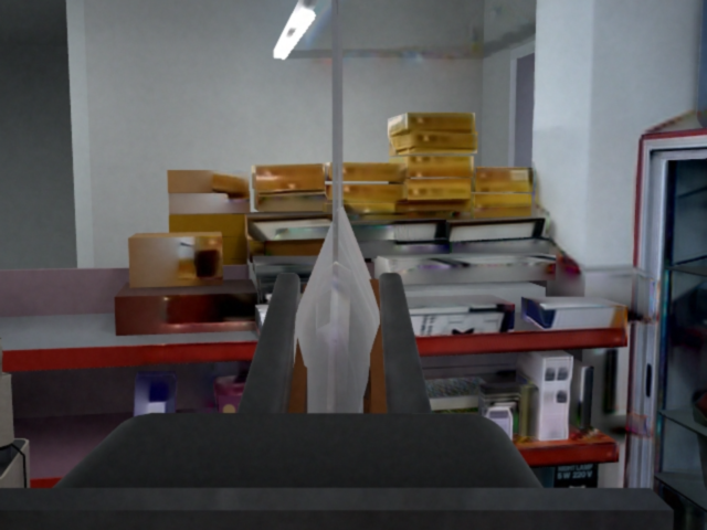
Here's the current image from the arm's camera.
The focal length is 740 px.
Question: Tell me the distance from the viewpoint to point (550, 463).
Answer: Approx. 199.0 cm

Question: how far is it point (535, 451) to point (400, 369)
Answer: Approx. 199.5 cm

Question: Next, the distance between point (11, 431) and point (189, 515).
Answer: Approx. 94.6 cm

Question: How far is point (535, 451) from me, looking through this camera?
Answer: Approx. 197.9 cm

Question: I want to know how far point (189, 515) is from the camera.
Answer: Approx. 2.5 cm

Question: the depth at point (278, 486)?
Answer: Approx. 3.1 cm

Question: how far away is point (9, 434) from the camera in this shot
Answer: Approx. 86.0 cm

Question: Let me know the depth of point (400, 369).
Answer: Approx. 10.5 cm

